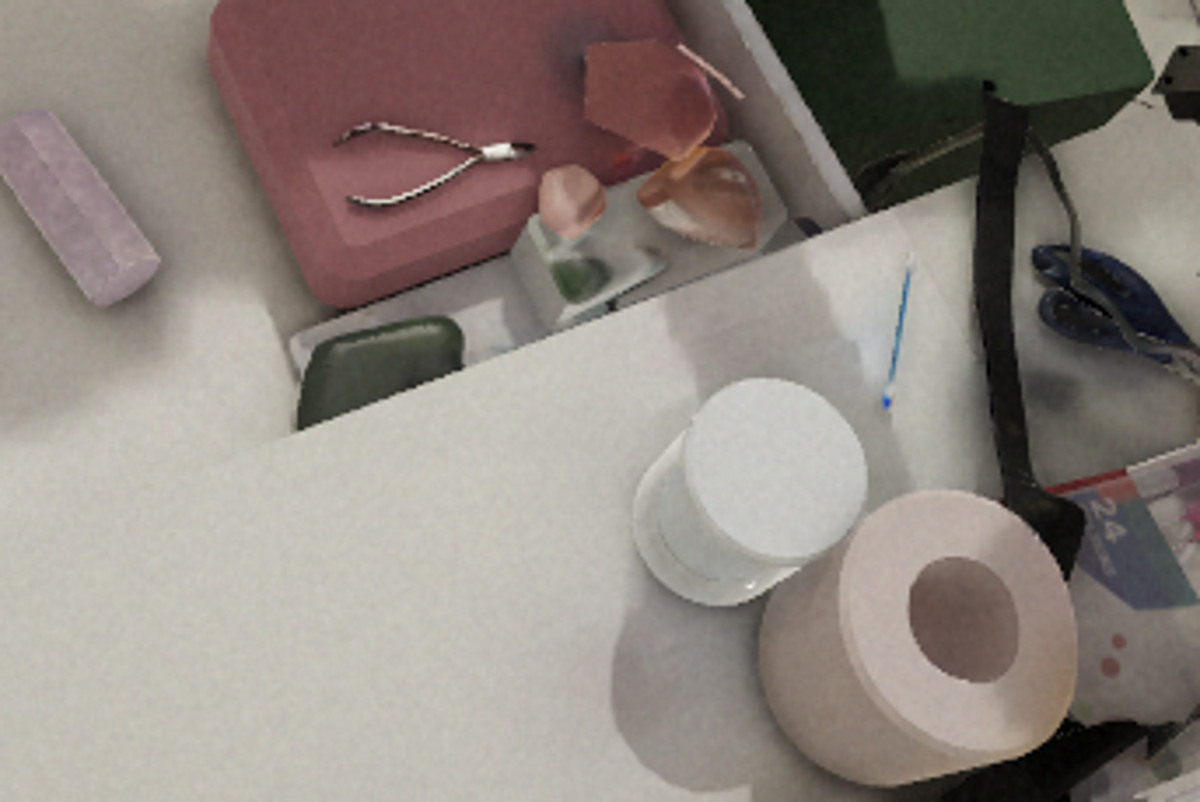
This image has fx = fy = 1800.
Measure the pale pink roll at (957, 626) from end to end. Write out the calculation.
Actual span ≈ 12.9 cm
Opposite edges: (759, 673), (1069, 600)
Span in pixels = √((1069 − 759)² + (673 − 600)²) = 318 px
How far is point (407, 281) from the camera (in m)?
0.88
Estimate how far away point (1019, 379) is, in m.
0.82
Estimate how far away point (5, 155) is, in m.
0.86
